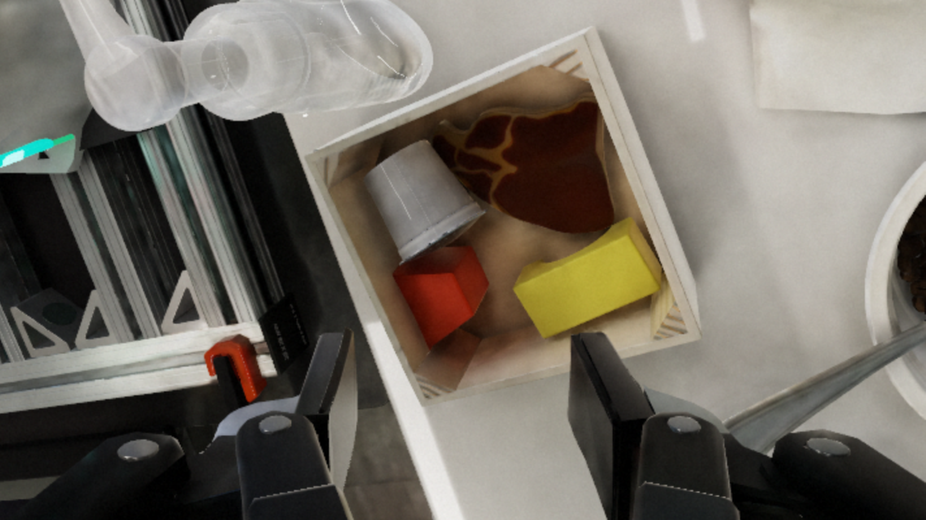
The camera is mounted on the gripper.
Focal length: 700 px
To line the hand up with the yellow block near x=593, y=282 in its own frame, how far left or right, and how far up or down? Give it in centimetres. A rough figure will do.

right by 7 centimeters, then down by 4 centimeters

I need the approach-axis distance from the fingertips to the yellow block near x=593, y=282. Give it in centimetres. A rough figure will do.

approx. 16 centimeters

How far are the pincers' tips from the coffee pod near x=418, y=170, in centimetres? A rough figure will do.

approx. 18 centimeters

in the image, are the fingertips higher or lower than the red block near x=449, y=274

lower

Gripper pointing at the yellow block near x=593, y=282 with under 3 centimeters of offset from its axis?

no

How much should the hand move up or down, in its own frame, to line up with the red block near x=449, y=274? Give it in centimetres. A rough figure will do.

down by 4 centimeters

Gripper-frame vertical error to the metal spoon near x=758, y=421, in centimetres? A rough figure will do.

down by 7 centimeters

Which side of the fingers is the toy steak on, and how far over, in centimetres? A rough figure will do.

right by 3 centimeters

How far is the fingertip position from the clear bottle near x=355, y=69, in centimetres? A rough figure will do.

approx. 15 centimeters

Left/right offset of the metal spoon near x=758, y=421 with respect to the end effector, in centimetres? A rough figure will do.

right by 12 centimeters

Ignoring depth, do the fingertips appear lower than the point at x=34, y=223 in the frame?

yes

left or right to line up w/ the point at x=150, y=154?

left

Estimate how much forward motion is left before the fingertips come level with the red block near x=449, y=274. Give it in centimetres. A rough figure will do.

approx. 17 centimeters

